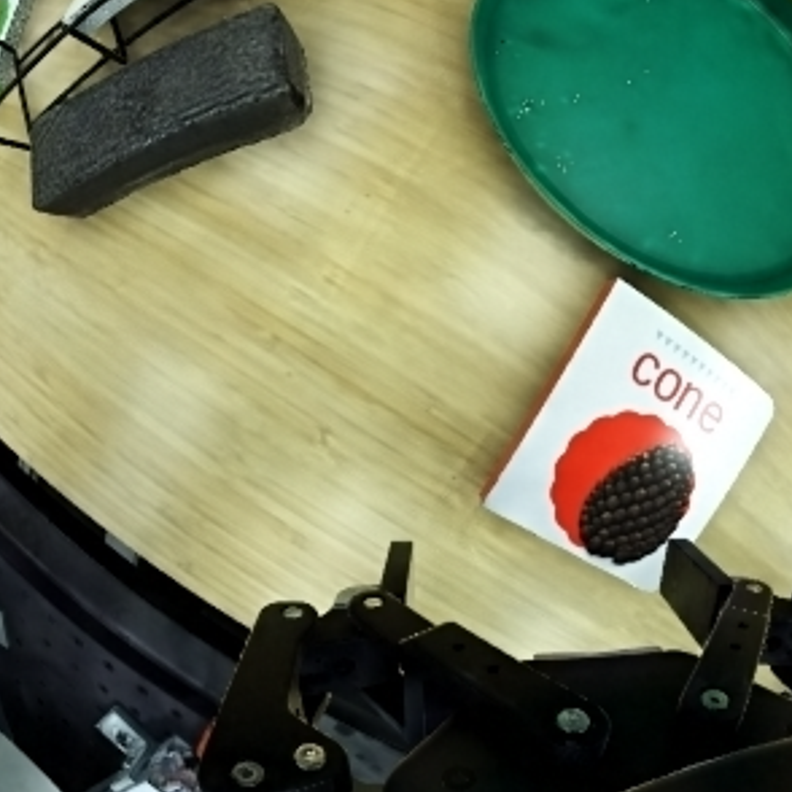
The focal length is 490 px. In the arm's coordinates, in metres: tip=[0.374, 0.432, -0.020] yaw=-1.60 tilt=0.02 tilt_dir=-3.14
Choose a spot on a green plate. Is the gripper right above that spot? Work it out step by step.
Green plate: at (610, 76)
Where the gripper would land: (530, 530)
Offset right in the picture: about 0.032 m
Offset up in the picture: about 0.185 m
Picture right, in the arm's axes = (cos(yaw), sin(yaw)) = (cos(-1.60), sin(-1.60)) = (-0.029, -1.000)
Picture up, in the arm's axes = (-sin(yaw), cos(yaw)) = (1.000, -0.029)
Move = offset right * picture right + offset up * picture up = 0.032 * (-0.029, -1.000) + 0.185 * (1.000, -0.029) = (0.184, -0.037) m
New position = tip + move = (0.374, 0.432) + (0.184, -0.037) = (0.558, 0.395) m
Distance to move = sqrt(0.184^2 + (-0.037)^2) = 0.188 m
Lined up (within 0.02 m)? 0.188 >= 0.02, so no
